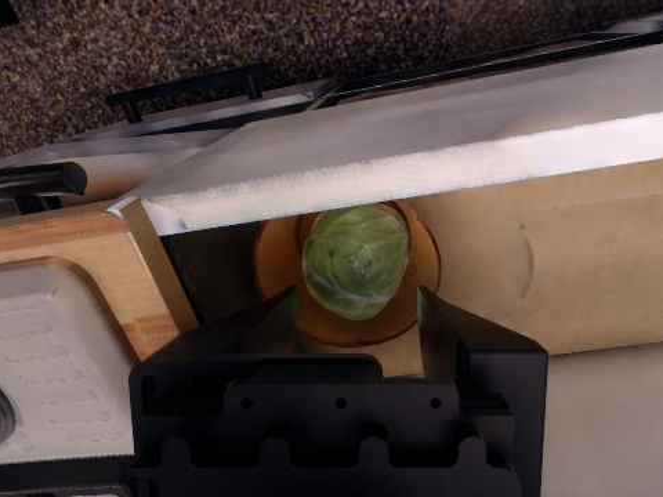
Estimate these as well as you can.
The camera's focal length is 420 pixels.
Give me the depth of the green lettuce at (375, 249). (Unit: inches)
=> ~7.0 inches
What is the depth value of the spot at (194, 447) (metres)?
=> ~0.090 metres
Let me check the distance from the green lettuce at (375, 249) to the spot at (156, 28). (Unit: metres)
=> ~0.591 metres
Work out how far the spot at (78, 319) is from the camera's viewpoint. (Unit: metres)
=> ~0.138 metres
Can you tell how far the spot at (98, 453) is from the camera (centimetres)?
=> ~16.4 centimetres
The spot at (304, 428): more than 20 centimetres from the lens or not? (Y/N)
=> N
